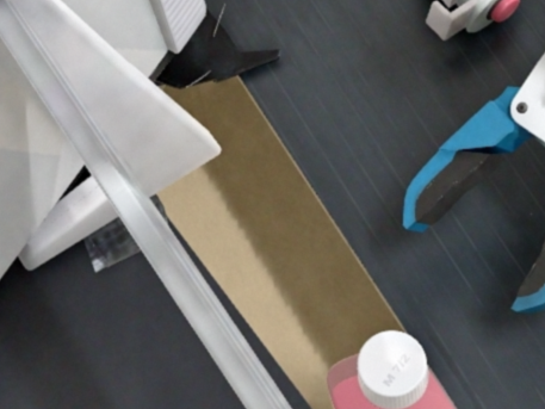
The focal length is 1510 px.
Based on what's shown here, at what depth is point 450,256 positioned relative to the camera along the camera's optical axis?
920 millimetres

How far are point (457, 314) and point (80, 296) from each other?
0.231 metres

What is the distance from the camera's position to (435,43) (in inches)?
38.68

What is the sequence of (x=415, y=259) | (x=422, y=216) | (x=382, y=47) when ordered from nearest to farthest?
(x=422, y=216) < (x=415, y=259) < (x=382, y=47)

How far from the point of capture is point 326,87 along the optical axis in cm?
97.8

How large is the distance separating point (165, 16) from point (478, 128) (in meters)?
0.199

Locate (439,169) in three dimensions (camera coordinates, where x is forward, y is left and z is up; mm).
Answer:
(858, -95, 20)

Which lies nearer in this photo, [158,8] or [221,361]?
[221,361]

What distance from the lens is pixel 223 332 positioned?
2.051 ft

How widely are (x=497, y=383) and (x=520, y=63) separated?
215 millimetres

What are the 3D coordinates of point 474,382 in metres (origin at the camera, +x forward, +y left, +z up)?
(0.886, -0.118, -0.104)

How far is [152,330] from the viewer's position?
91.9 centimetres

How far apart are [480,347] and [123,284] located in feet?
0.725

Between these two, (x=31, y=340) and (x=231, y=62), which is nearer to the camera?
(x=31, y=340)

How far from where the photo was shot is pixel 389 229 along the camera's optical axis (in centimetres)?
93.2

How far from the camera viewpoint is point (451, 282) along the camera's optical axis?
0.914m

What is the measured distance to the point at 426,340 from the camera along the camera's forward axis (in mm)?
900

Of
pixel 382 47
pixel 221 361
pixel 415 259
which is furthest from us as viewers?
pixel 382 47

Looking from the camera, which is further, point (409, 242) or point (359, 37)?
point (359, 37)

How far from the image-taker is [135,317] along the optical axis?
0.924 metres

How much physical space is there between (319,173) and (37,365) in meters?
0.211

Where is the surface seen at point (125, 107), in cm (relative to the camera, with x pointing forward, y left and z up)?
(84.7, 8.2, 5.4)

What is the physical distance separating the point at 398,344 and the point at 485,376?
5.8 cm
